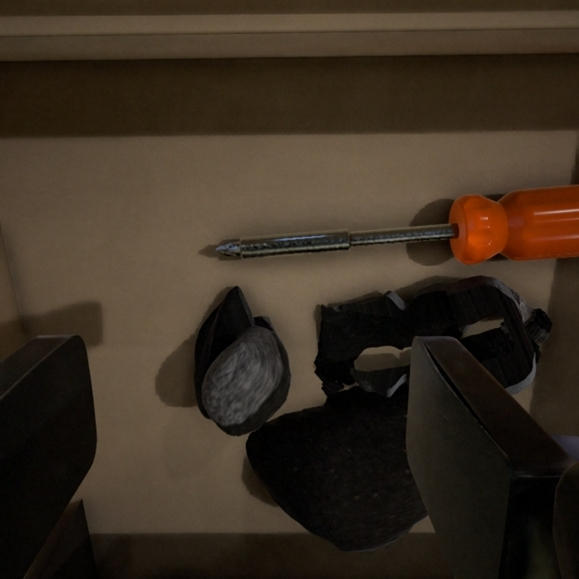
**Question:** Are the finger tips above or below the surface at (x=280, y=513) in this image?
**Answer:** Above

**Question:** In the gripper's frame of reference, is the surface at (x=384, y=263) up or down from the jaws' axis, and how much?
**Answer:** Down 0.4 inches

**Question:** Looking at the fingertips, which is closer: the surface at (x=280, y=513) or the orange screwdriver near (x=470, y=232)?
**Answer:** The orange screwdriver near (x=470, y=232)

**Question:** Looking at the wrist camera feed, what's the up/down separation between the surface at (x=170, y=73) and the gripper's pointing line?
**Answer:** Up 2.8 inches

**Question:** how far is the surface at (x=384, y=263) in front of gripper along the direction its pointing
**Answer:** About 6.2 inches

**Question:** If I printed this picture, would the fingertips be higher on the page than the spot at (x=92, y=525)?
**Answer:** Yes

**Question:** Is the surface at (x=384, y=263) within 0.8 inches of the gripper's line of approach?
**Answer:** No

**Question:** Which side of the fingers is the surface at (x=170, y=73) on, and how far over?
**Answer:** Left 1.7 inches

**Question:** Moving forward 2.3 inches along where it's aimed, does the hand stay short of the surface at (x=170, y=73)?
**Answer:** Yes

